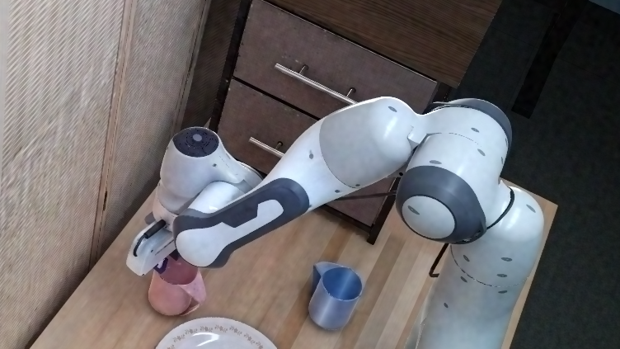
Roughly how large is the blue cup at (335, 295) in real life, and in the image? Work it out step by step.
Actual size: about 12.3 cm
Opposite edges: (332, 330), (339, 265)
Size in pixels = sqrt((339 - 332)^2 + (330 - 265)^2) = 65 px
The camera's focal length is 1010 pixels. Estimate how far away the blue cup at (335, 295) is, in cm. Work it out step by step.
Distance from the camera = focal length * actual size / size in pixels = 1010 * 12.3 / 65 = 191.1 cm
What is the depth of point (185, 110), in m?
2.320
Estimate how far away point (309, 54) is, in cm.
184.0
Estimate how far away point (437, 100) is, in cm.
177.0
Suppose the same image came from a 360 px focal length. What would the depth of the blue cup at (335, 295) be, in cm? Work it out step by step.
Distance from the camera = focal length * actual size / size in pixels = 360 * 12.3 / 65 = 68.1 cm
